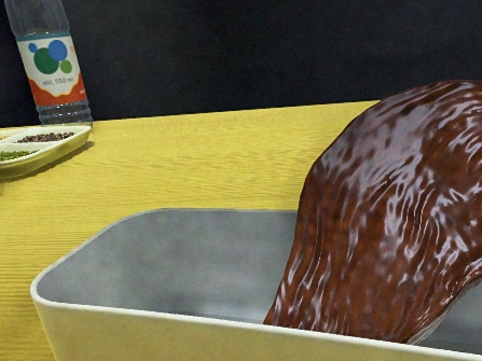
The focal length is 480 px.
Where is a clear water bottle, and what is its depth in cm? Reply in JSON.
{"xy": [68, 97], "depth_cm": 59.2}
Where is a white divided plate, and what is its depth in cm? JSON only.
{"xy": [30, 162], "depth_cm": 45.7}
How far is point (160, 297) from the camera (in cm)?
20.3
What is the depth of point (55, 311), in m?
0.131
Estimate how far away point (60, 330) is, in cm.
13.4
